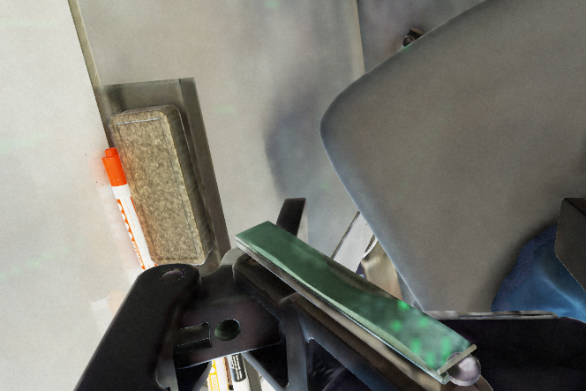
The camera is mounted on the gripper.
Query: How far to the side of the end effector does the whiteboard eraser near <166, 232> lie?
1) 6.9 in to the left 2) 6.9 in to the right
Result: 1
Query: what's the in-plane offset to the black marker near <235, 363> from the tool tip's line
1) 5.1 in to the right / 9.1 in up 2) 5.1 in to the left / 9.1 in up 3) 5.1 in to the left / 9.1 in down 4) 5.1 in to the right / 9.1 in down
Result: 3
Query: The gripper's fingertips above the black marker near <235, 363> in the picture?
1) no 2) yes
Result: 2
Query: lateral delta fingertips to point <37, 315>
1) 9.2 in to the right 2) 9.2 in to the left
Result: 2
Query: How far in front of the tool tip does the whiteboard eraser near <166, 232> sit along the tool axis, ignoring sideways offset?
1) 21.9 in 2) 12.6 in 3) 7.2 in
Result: 3
